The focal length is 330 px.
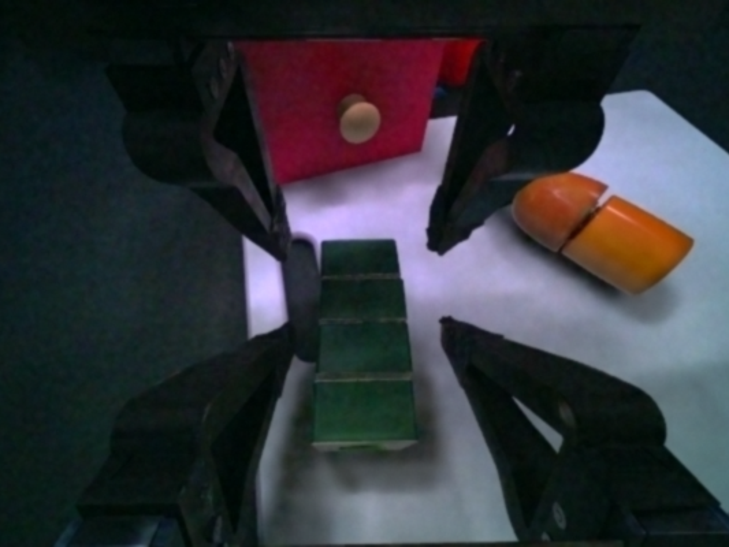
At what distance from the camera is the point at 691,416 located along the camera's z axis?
6.20 inches

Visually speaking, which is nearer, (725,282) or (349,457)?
(349,457)

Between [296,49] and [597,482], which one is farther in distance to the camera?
[296,49]

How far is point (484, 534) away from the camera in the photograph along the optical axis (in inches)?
5.15

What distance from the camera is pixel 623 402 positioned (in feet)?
0.25

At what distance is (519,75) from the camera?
8.5cm

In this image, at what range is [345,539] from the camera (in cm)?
12.8

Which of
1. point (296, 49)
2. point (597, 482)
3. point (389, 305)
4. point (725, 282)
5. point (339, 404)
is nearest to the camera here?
point (597, 482)

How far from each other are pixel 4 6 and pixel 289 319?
0.15m

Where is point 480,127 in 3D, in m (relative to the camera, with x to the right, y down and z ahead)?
(0.042, -0.053, 0.123)

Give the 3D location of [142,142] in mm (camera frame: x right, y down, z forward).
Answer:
(-54, -32, 79)

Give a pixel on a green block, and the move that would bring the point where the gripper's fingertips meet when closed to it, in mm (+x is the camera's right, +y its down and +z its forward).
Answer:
(335, 305), offset (-13, -10, -10)

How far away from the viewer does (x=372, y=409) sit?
118mm

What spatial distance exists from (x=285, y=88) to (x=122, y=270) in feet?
0.47

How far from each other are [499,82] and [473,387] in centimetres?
10.1

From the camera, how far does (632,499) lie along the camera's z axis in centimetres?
6.4

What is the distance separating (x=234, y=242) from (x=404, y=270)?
0.11m

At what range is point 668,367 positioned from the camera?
0.556 ft
